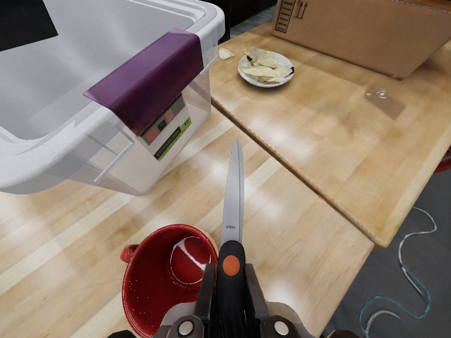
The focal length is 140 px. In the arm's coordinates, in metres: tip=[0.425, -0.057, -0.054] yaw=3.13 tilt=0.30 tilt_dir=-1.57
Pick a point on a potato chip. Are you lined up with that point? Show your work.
Potato chip: at (282, 71)
Going straight down, the gripper lands at: (229, 278)
Gap right in the image: about 0.137 m
Gap up in the image: about 0.390 m
Image right, in the arm's axes = (cos(yaw), sin(yaw)) = (cos(3.13), sin(3.13)) = (-1.000, 0.012)
Image up, in the arm's axes = (-sin(yaw), cos(yaw)) = (-0.012, -1.000)
Move = gap right * image right + gap up * image up = 0.137 * (-1.000, 0.012) + 0.390 * (-0.012, -1.000) = (-0.142, -0.388) m
Goal = tip + move = (0.425, -0.057) + (-0.142, -0.388) = (0.283, -0.445) m
Distance to move = sqrt((-0.142)^2 + (-0.388)^2) = 0.413 m
Lined up (within 0.02 m)? 0.413 >= 0.02, so no
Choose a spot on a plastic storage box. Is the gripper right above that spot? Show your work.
Plastic storage box: at (179, 102)
Going straight down, the gripper lands at: (229, 278)
Gap right in the image: about -0.068 m
Gap up in the image: about 0.195 m
Image right, in the arm's axes = (cos(yaw), sin(yaw)) = (cos(3.13), sin(3.13)) = (-1.000, 0.012)
Image up, in the arm's axes = (-sin(yaw), cos(yaw)) = (-0.012, -1.000)
Move = gap right * image right + gap up * image up = -0.068 * (-1.000, 0.012) + 0.195 * (-0.012, -1.000) = (0.066, -0.196) m
Goal = tip + move = (0.425, -0.057) + (0.066, -0.196) = (0.491, -0.253) m
Distance to move = sqrt(0.066^2 + (-0.196)^2) = 0.207 m
Lined up (within 0.02 m)? 0.207 >= 0.02, so no
